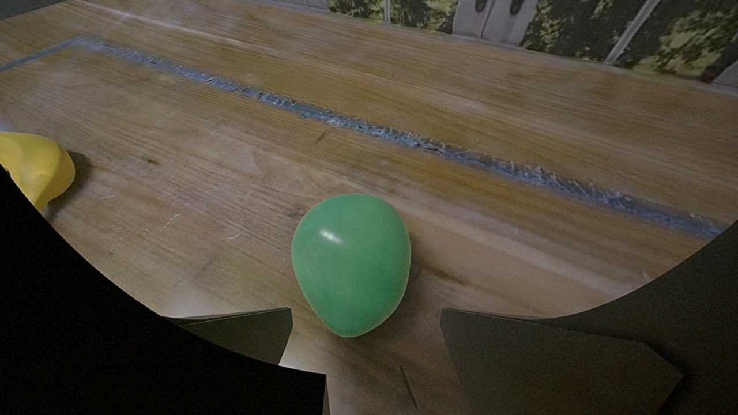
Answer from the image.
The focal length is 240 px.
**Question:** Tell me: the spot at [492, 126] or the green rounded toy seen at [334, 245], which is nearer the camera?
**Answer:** The green rounded toy seen at [334, 245]

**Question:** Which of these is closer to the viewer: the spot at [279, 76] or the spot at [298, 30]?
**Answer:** The spot at [279, 76]

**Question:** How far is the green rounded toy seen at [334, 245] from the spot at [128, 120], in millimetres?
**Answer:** 327mm

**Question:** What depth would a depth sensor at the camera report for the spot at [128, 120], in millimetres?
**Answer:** 272mm

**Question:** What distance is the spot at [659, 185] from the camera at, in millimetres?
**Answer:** 212mm

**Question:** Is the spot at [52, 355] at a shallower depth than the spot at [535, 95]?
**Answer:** Yes

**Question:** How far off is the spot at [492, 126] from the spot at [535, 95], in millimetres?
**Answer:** 89mm

